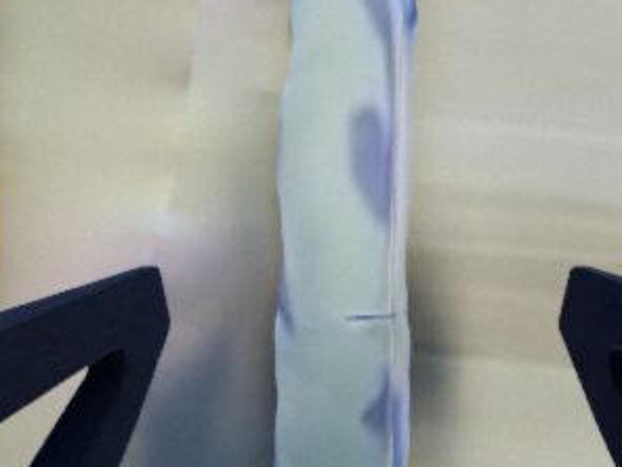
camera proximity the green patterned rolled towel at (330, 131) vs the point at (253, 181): the green patterned rolled towel at (330, 131)
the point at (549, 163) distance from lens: 14.7 cm
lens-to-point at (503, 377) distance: 15.6 cm
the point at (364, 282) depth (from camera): 12.4 cm
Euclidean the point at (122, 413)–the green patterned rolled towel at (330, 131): 8.4 cm
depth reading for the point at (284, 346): 13.2 cm
